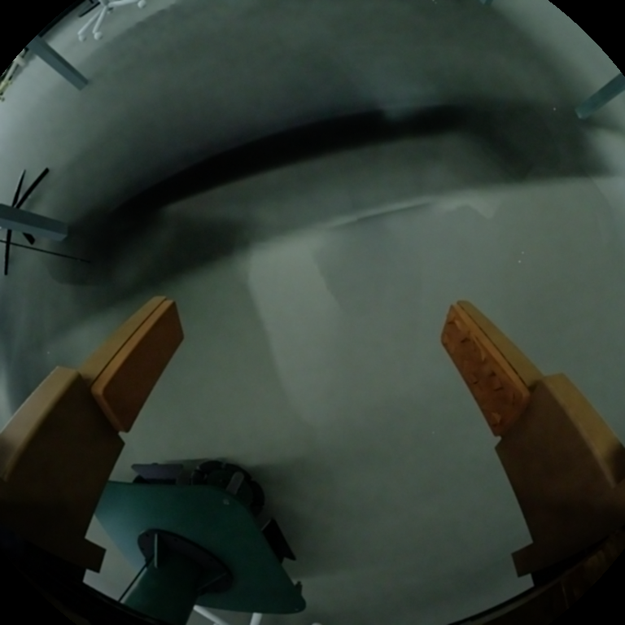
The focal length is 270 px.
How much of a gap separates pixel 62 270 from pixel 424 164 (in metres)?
1.206

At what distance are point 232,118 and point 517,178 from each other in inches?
34.18

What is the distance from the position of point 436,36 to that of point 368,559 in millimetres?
1946

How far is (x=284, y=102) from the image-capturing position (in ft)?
1.997

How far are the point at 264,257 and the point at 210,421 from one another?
44.7cm

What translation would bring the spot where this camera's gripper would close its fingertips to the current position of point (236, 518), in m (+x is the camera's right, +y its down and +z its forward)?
(-0.138, 0.372, 0.308)

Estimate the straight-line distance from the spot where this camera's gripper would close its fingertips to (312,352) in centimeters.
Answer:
55.9

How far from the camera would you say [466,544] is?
61.1cm

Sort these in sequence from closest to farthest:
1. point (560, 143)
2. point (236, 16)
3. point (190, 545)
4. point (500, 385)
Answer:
point (500, 385) → point (190, 545) → point (560, 143) → point (236, 16)

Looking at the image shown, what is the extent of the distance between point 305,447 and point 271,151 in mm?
767

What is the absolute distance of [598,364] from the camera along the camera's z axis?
1.886 feet

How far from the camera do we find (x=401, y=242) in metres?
0.605

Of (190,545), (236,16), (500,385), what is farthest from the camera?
(236,16)

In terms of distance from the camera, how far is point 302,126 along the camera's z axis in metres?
0.608

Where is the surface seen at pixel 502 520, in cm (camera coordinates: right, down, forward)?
(70.0, 76.6, 60.3)

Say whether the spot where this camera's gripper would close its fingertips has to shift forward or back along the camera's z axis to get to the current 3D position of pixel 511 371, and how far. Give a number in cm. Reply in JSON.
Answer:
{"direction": "back", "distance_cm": 2.7}

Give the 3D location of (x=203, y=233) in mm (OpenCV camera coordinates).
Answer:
(-275, -199, 626)

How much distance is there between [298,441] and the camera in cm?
62.7

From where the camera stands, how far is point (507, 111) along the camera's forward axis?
57.3cm

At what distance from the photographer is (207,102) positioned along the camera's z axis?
24.36 inches

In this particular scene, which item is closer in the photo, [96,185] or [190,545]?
[190,545]

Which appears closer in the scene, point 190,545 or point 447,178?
point 190,545

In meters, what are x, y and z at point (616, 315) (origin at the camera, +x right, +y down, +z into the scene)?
(1.187, 0.011, 0.565)

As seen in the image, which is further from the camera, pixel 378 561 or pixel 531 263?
pixel 378 561

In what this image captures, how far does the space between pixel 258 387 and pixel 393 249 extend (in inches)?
18.23

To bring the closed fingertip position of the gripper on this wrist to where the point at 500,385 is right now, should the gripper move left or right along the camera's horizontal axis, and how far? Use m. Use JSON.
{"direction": "right", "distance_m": 0.036}

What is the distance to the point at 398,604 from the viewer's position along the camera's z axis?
629mm
